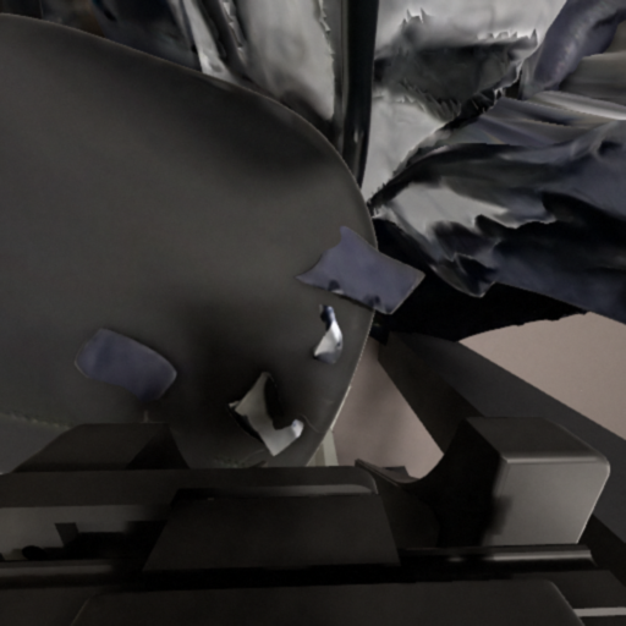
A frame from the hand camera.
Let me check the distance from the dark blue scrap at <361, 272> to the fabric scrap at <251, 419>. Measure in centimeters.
The distance is about 16.8 cm.
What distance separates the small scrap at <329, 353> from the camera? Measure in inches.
The camera is 8.0 in from the small scrap at <329, 353>.
